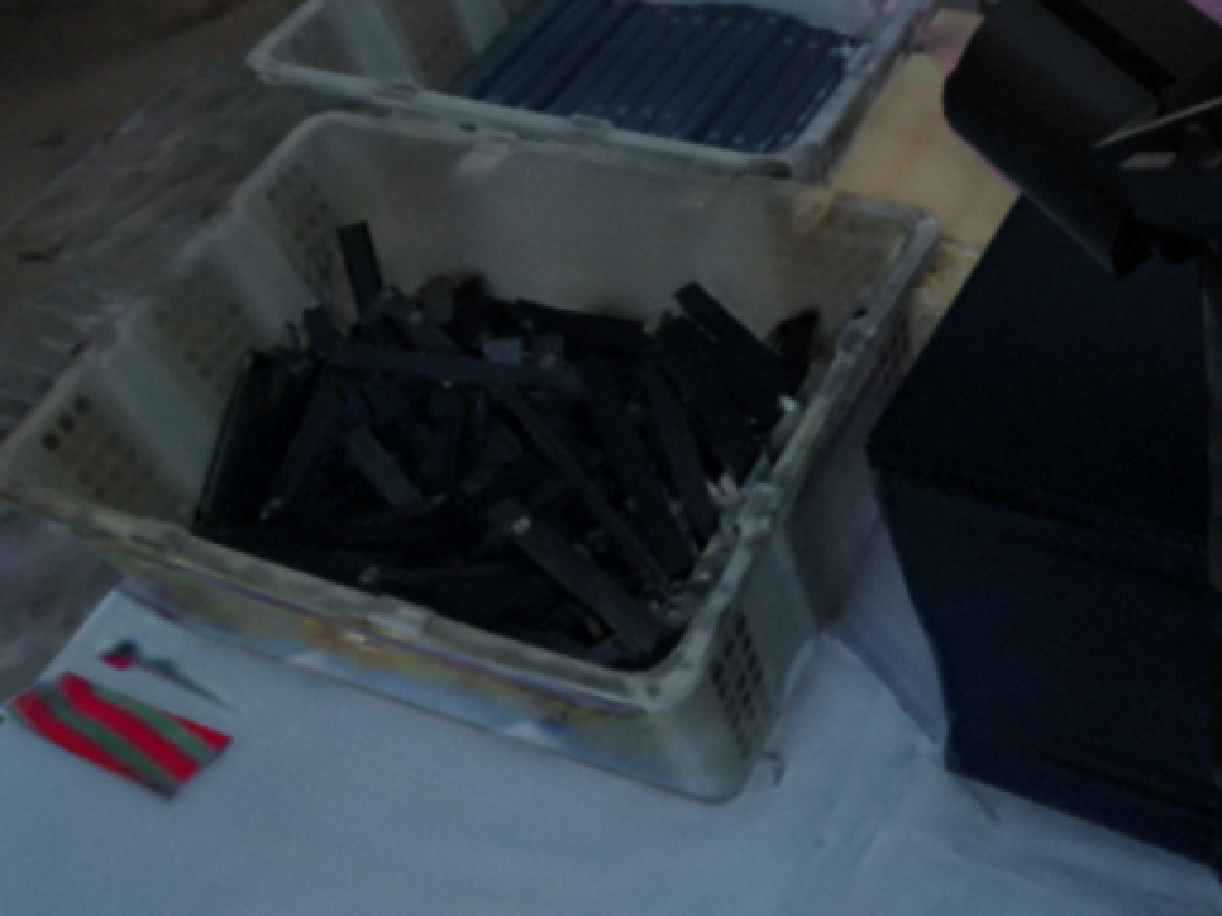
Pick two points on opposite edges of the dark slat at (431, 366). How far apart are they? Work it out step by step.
Real size ≈ 16.8 cm
Endpoints: (331, 354), (586, 385)
Size in pixels = √((586 - 331)² + (385 - 354)²) = 257 px
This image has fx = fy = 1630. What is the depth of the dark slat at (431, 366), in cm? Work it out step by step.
Depth = focal length × real size / size in pixels = 1630 × 16.8 / 257 = 106.6 cm
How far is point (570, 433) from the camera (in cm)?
105.2
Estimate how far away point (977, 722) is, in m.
0.814
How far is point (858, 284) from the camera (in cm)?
101.1
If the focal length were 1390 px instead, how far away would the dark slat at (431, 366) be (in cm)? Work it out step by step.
Depth = focal length × real size / size in pixels = 1390 × 16.8 / 257 = 90.9 cm
